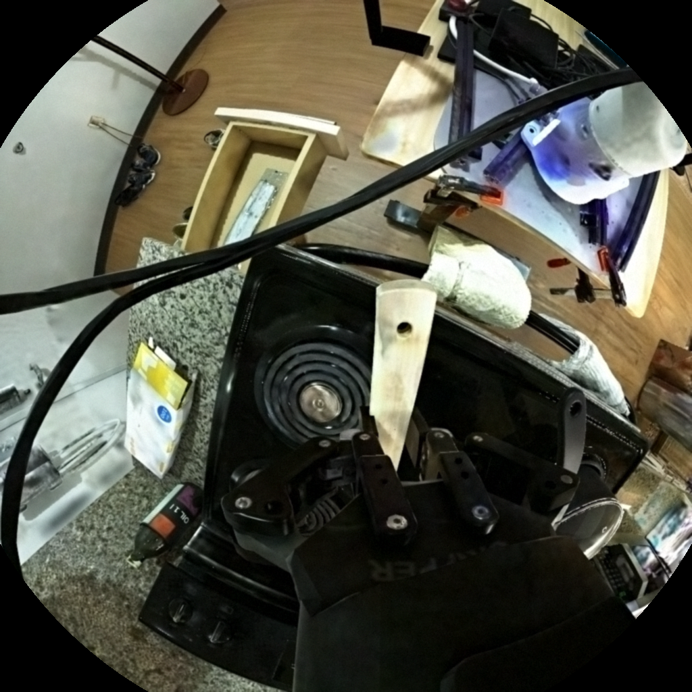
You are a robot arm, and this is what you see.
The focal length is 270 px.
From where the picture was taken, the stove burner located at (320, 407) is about 329 millimeters away.
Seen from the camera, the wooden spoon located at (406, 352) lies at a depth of 127 millimeters.
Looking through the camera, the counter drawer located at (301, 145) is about 396 millimeters away.
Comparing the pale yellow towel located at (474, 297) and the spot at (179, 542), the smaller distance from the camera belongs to the pale yellow towel located at (474, 297).
